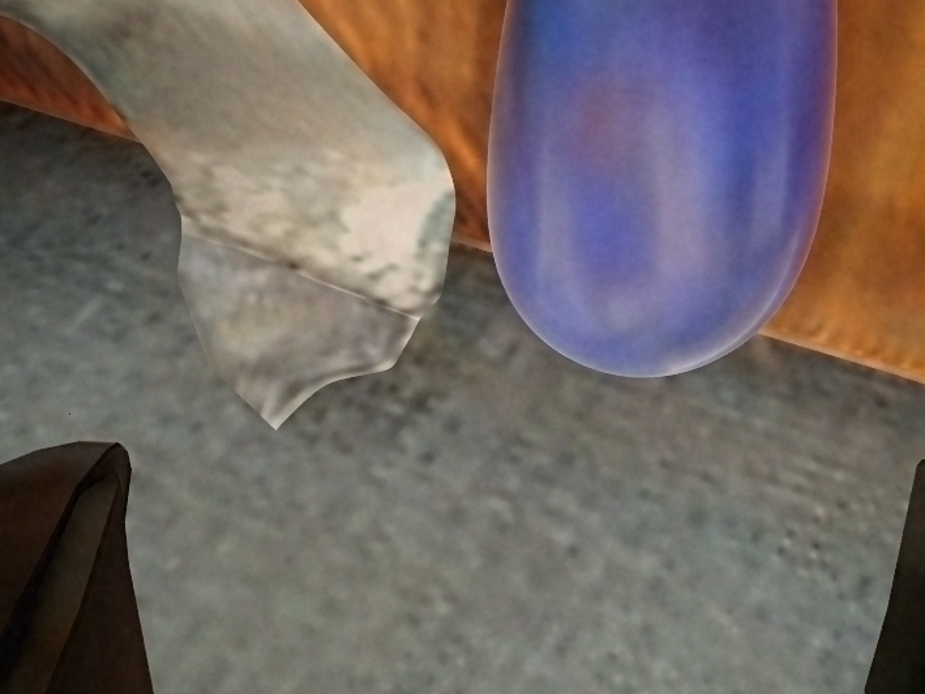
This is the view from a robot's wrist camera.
The up/down move of the end effector in its own frame that lines it up with the spot at pixel (x=358, y=685) is 0.062 meters down.
The lateral move that lines the hand up with the purple toy eggplant is 0.016 meters right.
In this camera frame, the fingers aim at the purple toy eggplant once they move up.
In the pointing direction, the distance still to close between the jaws and the purple toy eggplant is 0.044 meters.
The side offset from the fingertips to the spot at pixel (x=358, y=685) works out to 0.021 meters left.
The arm's lateral step to align the jaws with the spot at pixel (x=392, y=240) is 0.020 meters left.
